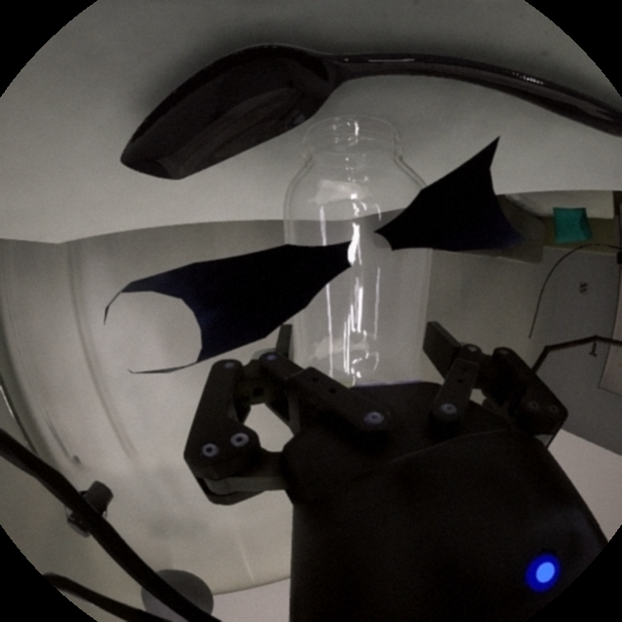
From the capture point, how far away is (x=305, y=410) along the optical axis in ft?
0.32

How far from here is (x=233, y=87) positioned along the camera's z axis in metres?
0.07

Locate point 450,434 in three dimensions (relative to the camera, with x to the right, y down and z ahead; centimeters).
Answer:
(4.5, 4.0, 6.8)

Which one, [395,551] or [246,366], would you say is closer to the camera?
[395,551]

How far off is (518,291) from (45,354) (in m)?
2.48

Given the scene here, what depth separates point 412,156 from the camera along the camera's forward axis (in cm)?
15.7

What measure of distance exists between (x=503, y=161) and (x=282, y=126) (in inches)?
6.35

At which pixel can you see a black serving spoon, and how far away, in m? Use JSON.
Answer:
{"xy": [289, 80], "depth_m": 0.071}

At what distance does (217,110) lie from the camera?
78mm

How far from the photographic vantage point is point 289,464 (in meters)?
0.07

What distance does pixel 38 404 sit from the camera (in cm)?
45.0

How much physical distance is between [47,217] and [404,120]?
0.34 m

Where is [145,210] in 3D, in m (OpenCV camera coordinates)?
(-0.207, -0.126, 0.262)

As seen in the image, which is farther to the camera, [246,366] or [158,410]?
[158,410]

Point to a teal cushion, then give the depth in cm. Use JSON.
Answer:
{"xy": [572, 226], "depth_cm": 80.8}

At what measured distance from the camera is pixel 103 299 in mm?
530

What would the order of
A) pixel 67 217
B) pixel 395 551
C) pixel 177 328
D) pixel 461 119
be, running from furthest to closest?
1. pixel 177 328
2. pixel 67 217
3. pixel 461 119
4. pixel 395 551

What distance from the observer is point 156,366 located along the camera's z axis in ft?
2.04

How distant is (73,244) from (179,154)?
0.68m
